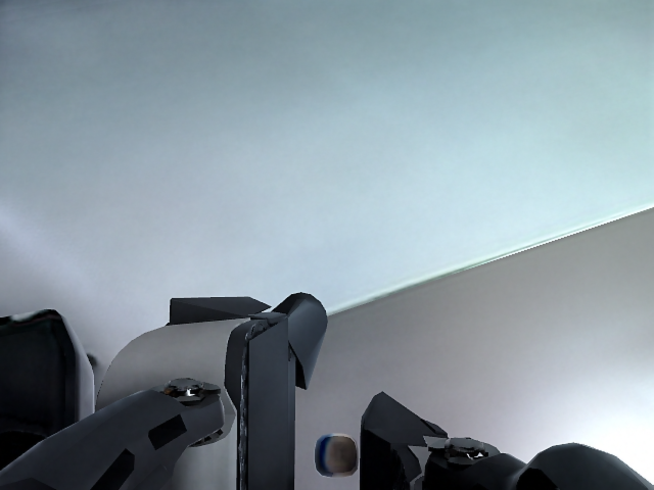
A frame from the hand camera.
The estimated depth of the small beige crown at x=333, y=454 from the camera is 116 millimeters.
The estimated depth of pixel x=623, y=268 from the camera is 195 millimeters.
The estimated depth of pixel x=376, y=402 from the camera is 113 millimeters.
